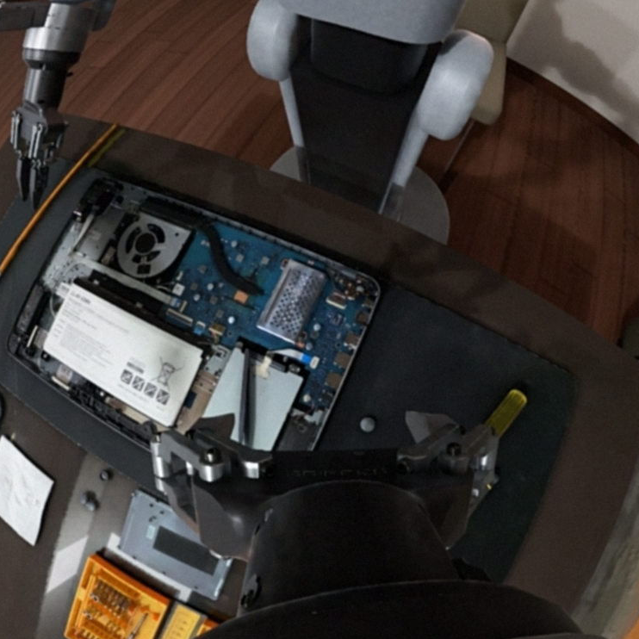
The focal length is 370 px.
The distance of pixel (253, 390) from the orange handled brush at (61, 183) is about 38.3 centimeters.
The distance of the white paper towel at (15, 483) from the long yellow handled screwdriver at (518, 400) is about 58.4 centimeters.
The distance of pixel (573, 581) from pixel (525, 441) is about 22.8 centimeters.
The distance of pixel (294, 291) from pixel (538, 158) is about 159.3 centimeters.
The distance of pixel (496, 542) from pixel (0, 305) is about 66.7 centimeters.
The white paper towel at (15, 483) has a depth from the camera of 30.7 centimeters.
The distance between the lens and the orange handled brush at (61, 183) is 39.0 centimeters.
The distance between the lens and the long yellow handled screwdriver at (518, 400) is 33.8 centimeters.
